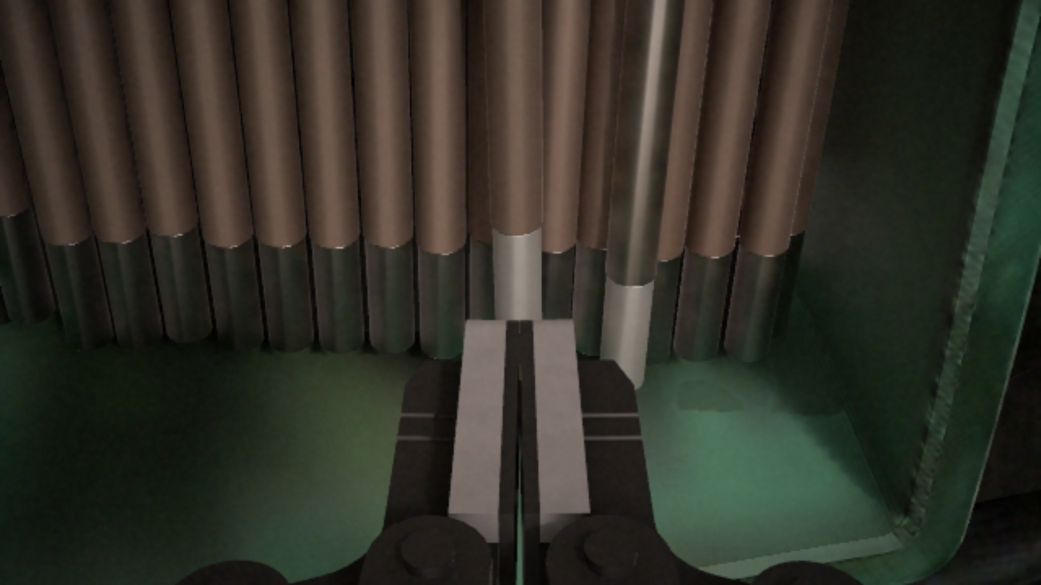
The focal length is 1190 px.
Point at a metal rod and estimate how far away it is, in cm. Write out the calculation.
Pixel: (503, 117)
Opposite edges: (488, 161), (543, 160)
Size in pixels = √((543 - 488)² + (161 - 160)²) = 55 px
Real size ≈ 1.3 cm
Depth = focal length × real size / size in pixels = 1190 × 1.3 / 55 = 28.1 cm
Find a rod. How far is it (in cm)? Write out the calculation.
Pixel: (433, 57)
Opposite edges: (415, 179), (464, 179)
Size in pixels = 464 - 415 = 49 px
Real size ≈ 1.2 cm
Depth = focal length × real size / size in pixels = 1190 × 1.2 / 49 = 29.1 cm
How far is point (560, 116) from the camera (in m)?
0.274
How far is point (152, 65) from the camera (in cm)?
26.9
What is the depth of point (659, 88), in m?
0.259
